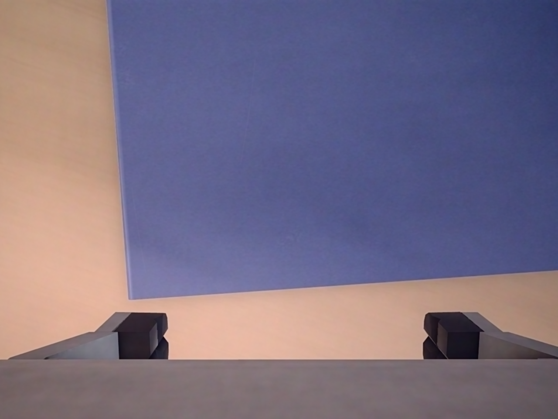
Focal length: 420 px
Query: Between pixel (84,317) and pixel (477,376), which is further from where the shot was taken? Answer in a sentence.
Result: Of pixel (477,376) and pixel (84,317), the more remote from the camera is pixel (84,317).
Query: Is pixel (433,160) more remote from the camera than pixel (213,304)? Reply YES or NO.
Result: NO
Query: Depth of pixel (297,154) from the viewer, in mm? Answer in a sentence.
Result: Pixel (297,154) is at a depth of 173 mm.
